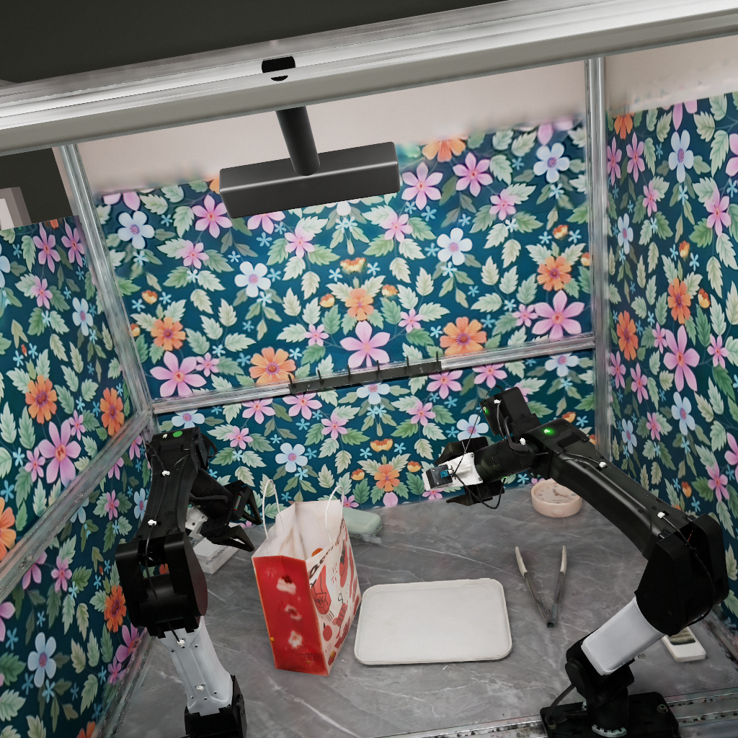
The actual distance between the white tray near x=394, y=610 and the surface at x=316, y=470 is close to 0.5 m.
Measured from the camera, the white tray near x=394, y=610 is 1.3 m away.
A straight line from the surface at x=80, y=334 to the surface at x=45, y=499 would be 0.4 m long.
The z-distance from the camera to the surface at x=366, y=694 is 1.1 m.
